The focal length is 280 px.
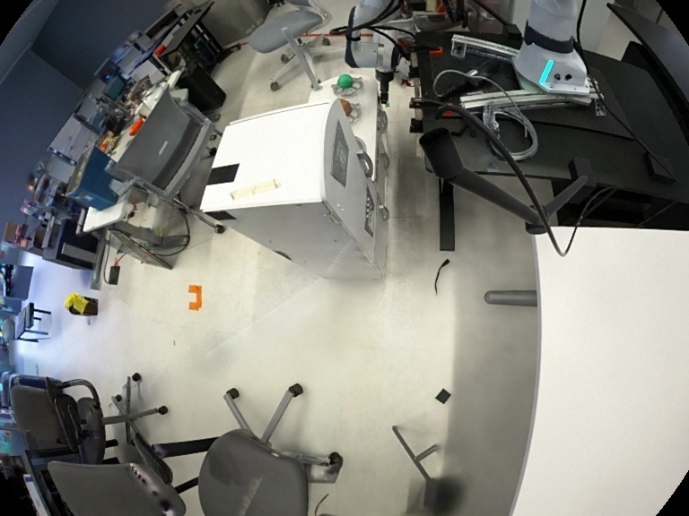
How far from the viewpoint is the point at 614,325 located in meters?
0.354

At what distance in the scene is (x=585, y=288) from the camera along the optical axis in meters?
0.393

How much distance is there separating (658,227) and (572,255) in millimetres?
1152

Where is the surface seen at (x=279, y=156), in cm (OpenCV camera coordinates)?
(-13.4, -21.0, 53.9)

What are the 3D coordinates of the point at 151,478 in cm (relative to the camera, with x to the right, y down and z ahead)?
(-75.3, 86.1, 65.1)

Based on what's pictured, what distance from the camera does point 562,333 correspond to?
1.279ft

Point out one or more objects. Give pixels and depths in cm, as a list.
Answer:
- grey appliance door [379,251]: 102.8 cm
- grey office chair [231,471]: 70.0 cm
- blue bin [85,191]: 97.7 cm

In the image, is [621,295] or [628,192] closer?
[621,295]

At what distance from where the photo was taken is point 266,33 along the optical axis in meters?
1.405

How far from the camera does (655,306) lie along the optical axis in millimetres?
322

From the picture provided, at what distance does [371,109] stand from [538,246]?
31.97 inches

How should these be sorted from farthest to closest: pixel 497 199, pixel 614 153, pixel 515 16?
pixel 515 16
pixel 614 153
pixel 497 199

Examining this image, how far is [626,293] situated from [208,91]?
261.1 cm

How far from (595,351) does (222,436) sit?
3.514 feet

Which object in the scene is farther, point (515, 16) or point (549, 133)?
point (515, 16)

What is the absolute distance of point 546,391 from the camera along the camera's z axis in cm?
37.2

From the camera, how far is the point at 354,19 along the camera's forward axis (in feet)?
1.849

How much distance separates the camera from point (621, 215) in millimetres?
683
